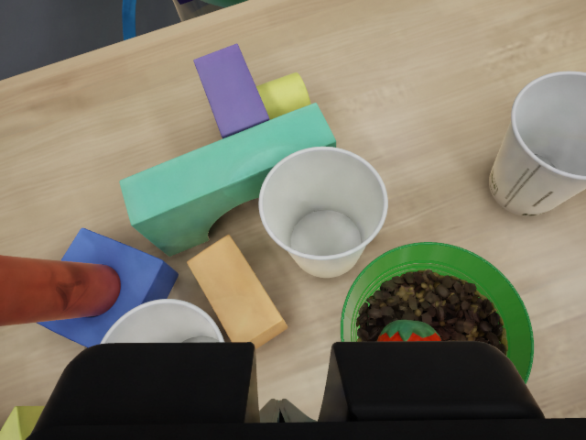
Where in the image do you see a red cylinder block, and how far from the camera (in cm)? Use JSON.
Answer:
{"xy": [23, 284], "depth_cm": 24.1}

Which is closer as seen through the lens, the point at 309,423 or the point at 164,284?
the point at 309,423

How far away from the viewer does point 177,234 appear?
1.161ft

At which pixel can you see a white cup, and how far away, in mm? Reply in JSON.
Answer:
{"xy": [333, 184], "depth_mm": 344}

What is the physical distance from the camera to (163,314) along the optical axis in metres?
0.299

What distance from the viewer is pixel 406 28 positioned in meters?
0.447

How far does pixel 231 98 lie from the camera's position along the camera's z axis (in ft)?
1.132

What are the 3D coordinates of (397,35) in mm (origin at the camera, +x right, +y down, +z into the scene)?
(99, -175, 446)

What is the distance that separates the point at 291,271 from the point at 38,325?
8.14 inches

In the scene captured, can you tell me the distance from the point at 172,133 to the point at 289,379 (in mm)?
239

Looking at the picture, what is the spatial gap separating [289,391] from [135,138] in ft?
0.854

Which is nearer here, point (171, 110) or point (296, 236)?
point (296, 236)

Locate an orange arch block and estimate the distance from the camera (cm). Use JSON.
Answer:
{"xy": [220, 282], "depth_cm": 33.4}

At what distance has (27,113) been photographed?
45.3 centimetres

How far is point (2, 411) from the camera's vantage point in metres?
0.354

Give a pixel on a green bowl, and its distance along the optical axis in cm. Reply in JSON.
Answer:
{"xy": [482, 269], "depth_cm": 31.9}

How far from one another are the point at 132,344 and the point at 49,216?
0.409 meters

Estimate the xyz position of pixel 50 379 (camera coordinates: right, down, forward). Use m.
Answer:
(-0.185, 0.122, 0.359)

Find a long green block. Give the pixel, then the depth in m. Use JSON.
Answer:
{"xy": [193, 178], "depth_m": 0.324}

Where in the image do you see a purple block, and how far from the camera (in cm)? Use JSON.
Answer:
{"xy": [244, 108], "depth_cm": 34.1}

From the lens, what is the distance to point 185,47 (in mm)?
464

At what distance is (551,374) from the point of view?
12.94 inches

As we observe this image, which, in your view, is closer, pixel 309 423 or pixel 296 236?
pixel 309 423
